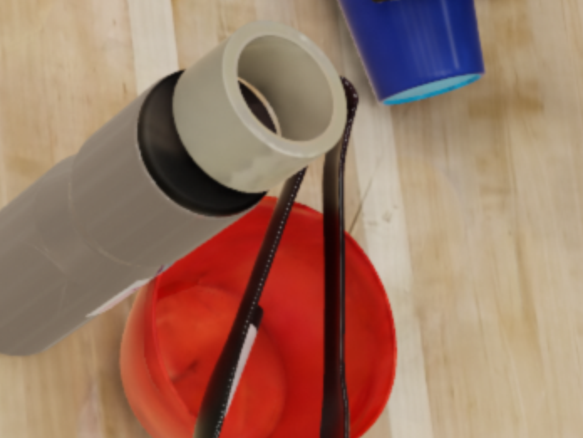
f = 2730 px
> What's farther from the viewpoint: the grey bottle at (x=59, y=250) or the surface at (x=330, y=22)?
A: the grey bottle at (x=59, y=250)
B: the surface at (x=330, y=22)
B
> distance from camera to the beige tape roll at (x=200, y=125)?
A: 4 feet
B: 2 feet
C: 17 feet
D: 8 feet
A
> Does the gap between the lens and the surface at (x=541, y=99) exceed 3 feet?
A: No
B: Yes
B
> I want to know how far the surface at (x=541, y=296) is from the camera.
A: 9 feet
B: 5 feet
B
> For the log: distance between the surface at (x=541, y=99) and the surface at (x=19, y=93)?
1 foot
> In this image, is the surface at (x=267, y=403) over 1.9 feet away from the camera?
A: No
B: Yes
B
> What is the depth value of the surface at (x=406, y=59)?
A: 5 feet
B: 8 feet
A
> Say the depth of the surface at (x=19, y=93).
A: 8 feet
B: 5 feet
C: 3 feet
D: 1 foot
B
